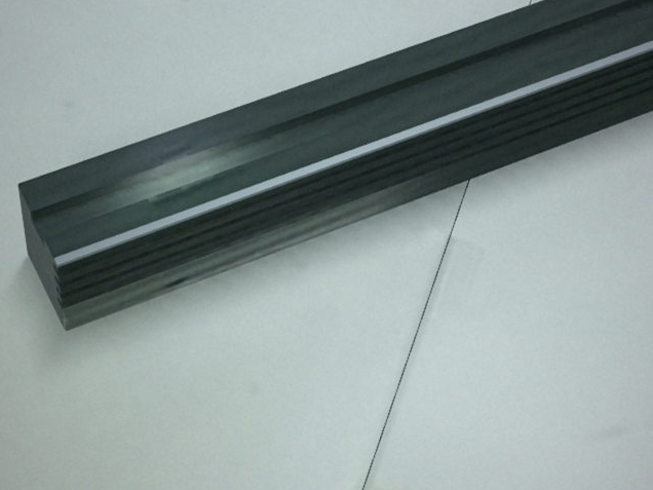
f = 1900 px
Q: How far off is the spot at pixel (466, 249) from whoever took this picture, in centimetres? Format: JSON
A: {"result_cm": 76.0}
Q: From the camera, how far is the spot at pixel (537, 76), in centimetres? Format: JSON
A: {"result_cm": 75.3}
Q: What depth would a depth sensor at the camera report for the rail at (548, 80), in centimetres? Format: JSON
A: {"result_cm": 75.1}
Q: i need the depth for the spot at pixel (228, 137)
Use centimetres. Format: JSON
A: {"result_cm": 72.8}
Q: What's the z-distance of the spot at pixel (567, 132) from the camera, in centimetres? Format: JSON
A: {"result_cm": 78.5}
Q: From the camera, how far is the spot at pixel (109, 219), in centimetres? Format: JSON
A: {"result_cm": 70.3}
